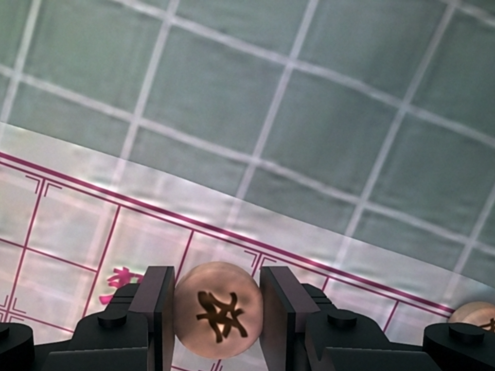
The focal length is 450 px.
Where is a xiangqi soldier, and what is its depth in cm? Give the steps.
Position in the image: (204, 308)
Opposite edges: (218, 261), (218, 359)
Size in the image = 359 − 261 = 98 px
Physical size ≈ 2.6 cm
Distance = focal length × physical size ÷ size in the image = 450 × 2.6 ÷ 98 = 11.9 cm
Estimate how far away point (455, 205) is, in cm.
18.2
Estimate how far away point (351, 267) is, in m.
0.186
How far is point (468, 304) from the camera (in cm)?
18.4
